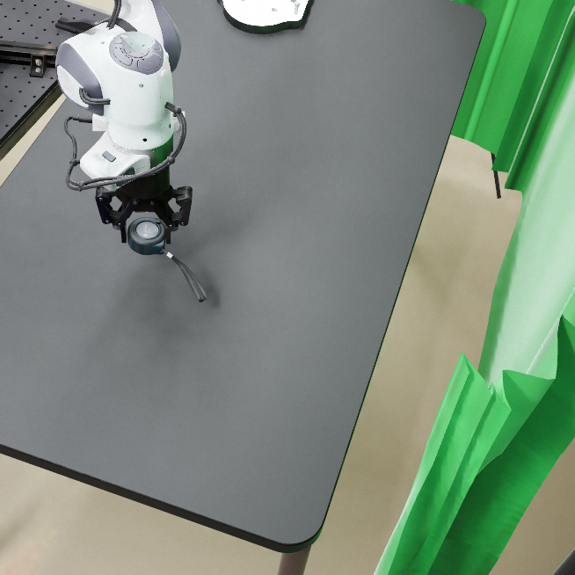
Between the spot at pixel 101,281 and the spot at pixel 259,498, what's closest to the camera?
The spot at pixel 259,498

Between the spot at pixel 272,116 and the tape measure at 147,236, what's closest to the camera?
The tape measure at 147,236

Between the spot at pixel 332,85 and the spot at pixel 312,413, what's closest to the camera?
The spot at pixel 312,413

